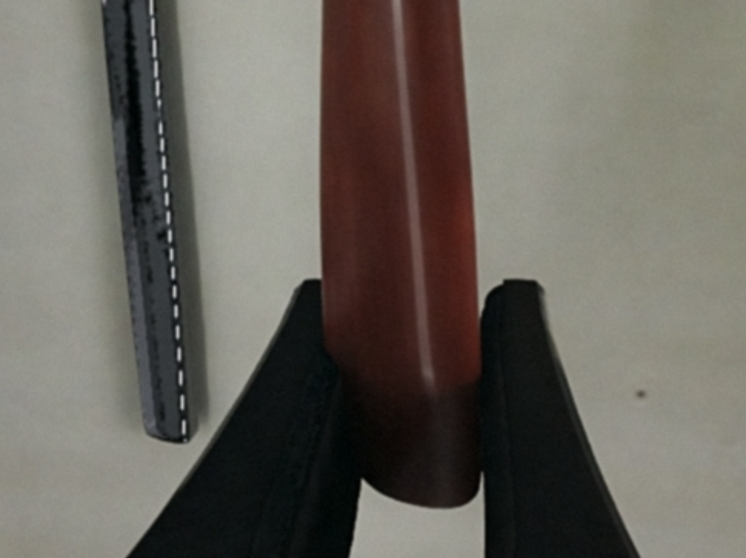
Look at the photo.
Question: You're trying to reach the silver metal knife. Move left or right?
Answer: left

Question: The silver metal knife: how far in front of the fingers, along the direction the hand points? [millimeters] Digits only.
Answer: 64

